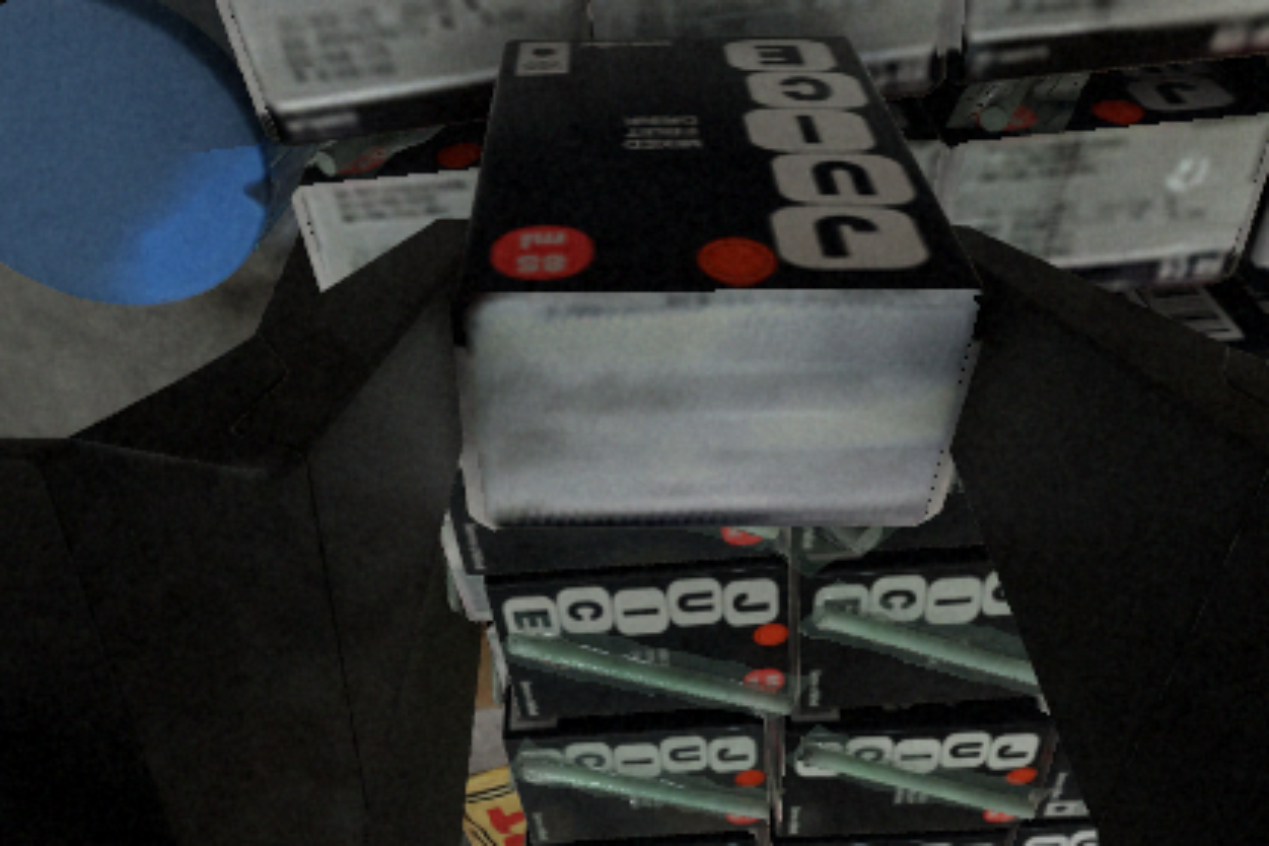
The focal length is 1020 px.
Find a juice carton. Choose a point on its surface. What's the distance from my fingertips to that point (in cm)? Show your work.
Where the fingertips would meet: pixel (685, 268), depth: about 11.1 cm
Juice carton: pixel (795, 336), depth: about 9.3 cm
Ahead = object depth - fingertip depth = 9.3 - 11.1 = -1.8 cm
Right of the fingertips: about 0.8 cm
Down from the fingertips: about 0.7 cm
Distance = sqrt(ahead^2 + right^2 + down^2) = sqrt((-1.8)^2 + 0.8^2 + 0.7^2) = 2.1 cm
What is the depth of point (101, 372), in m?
1.46
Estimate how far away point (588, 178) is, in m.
0.10
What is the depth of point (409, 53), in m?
0.14
